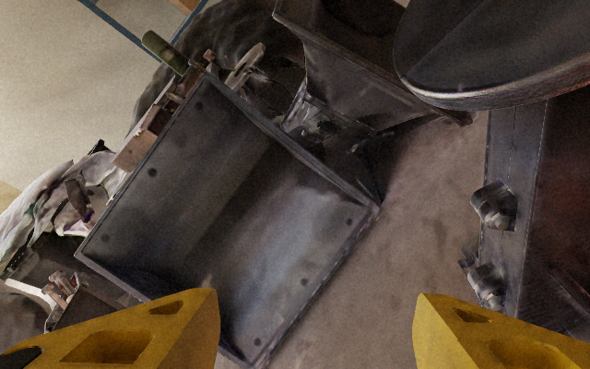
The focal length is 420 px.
Of the surface at (104, 366) and the surface at (262, 21), is the latter farther from the camera?
[A] No
[B] Yes
B
Of the two, the surface at (55, 331) and the surface at (352, 5), which is closest to the camera?
[A] the surface at (55, 331)
[B] the surface at (352, 5)
A
Compare the surface at (284, 286) with the surface at (547, 77): which one is closer to the camera?
[A] the surface at (547, 77)
[B] the surface at (284, 286)
A
Judge whether the surface at (253, 335) lies more than 19 cm away from the camera.
[A] No
[B] Yes
B
What distance is there between the surface at (253, 335) and the surface at (262, 21)?
[A] 70.3 cm
[B] 211.4 cm
[C] 121.9 cm
A
